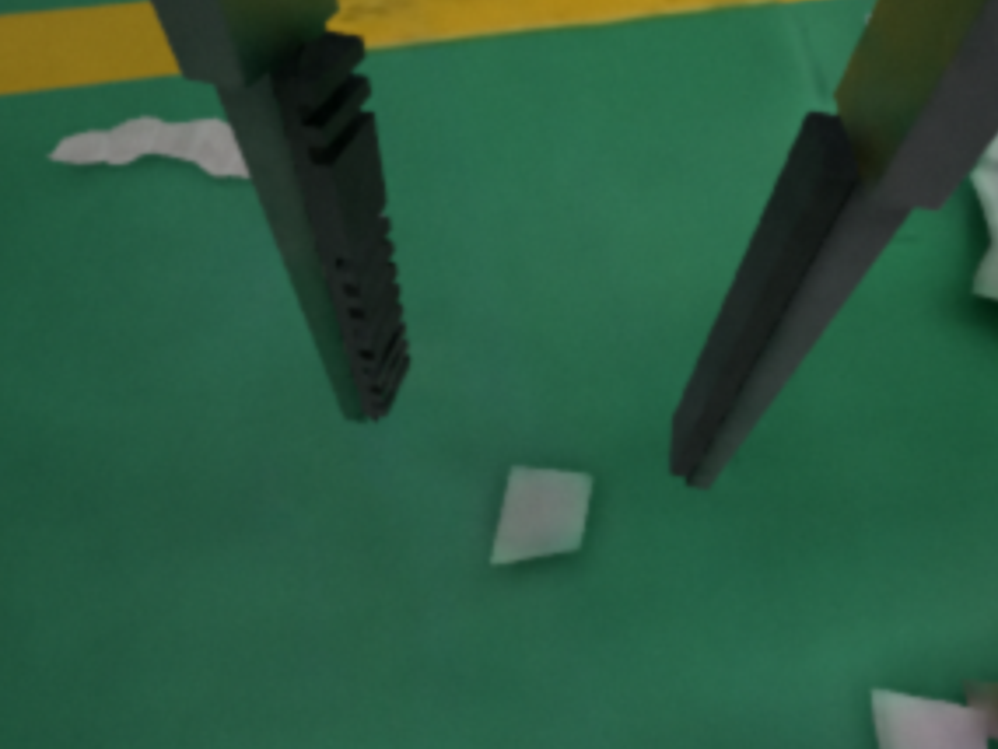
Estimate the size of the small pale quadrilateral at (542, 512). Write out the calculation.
Real size: about 2.3 cm
Endpoints: (535, 555), (550, 469)
Apparent size = sqrt((550 - 535)^2 + (555 - 469)^2) = 87 px
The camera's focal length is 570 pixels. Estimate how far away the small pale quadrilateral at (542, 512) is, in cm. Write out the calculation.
Distance = focal length * real size / apparent size = 570 * 2.3 / 87 = 15.1 cm
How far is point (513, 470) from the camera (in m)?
0.16
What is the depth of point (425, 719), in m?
0.14
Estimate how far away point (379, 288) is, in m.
0.08
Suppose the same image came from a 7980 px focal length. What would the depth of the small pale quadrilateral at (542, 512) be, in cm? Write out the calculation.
Distance = focal length * real size / apparent size = 7980 * 2.3 / 87 = 211.0 cm
